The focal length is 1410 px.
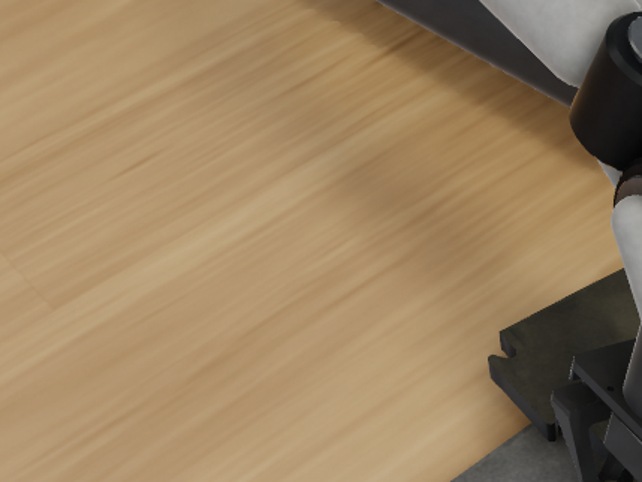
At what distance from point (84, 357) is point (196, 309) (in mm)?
85

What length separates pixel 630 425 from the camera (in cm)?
70.0

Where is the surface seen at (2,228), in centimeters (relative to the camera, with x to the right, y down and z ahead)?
(-24.8, -1.0, 109.9)

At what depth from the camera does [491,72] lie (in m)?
1.147

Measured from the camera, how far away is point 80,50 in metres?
1.270

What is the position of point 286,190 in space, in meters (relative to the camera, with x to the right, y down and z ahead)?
(-0.026, -0.038, 1.077)

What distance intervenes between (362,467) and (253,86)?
16.81 inches

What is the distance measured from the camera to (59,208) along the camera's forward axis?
1.106 metres

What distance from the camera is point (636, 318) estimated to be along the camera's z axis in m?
0.875

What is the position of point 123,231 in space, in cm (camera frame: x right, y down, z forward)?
(-15.0, -0.7, 107.3)

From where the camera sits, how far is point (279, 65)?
1203mm

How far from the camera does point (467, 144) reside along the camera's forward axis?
1.084 meters

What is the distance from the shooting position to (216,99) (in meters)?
1.181

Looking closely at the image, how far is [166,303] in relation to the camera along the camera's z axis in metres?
1.005
